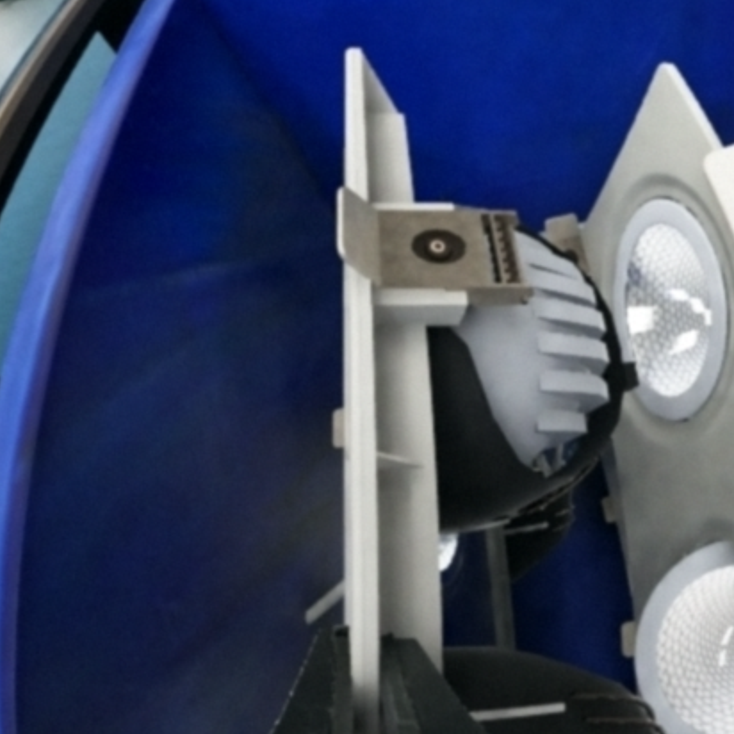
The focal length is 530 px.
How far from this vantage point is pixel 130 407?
128 millimetres

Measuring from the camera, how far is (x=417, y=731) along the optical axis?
55 millimetres

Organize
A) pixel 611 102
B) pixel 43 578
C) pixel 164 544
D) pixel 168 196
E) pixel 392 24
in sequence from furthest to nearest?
pixel 611 102
pixel 392 24
pixel 168 196
pixel 164 544
pixel 43 578

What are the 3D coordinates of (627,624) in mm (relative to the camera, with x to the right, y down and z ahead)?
(119, 123, 207)

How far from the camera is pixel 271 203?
23.2cm

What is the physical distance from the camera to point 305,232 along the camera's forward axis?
0.886ft

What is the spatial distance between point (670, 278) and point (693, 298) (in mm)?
15

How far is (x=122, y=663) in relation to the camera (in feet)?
0.35

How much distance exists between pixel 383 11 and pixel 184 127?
106 millimetres

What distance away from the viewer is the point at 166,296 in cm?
14.8

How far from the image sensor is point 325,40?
0.681 feet

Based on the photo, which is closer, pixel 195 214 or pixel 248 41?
pixel 195 214

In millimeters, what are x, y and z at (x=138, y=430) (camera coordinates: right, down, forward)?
(-59, 18, 129)

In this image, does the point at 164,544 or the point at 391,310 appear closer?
the point at 391,310

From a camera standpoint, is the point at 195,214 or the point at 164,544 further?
the point at 195,214

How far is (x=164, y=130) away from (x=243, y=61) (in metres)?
0.09

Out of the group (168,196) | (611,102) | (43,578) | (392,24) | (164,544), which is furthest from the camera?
(611,102)

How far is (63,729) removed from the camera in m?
0.08

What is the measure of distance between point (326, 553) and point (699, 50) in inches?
12.17

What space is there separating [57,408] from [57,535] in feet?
0.09

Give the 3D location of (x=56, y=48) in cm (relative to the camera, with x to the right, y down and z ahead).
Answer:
(-10.4, -10.2, 13.1)

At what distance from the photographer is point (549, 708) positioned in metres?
0.10
